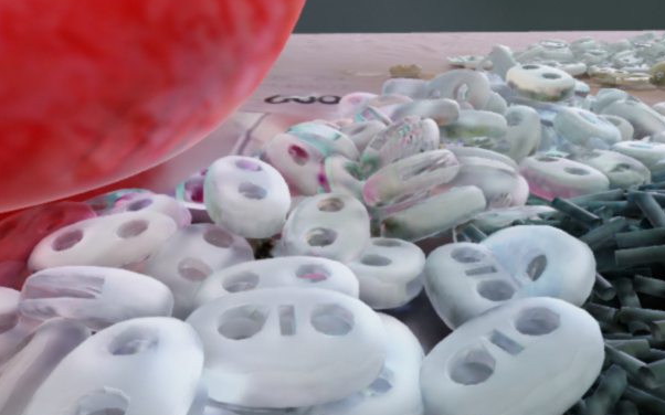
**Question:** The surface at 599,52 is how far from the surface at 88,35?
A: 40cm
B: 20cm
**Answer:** A

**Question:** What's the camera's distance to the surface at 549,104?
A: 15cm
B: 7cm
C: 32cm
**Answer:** A

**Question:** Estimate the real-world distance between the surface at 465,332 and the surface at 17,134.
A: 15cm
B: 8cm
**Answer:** B

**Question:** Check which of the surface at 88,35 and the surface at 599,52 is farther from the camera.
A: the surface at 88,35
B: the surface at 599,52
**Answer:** B

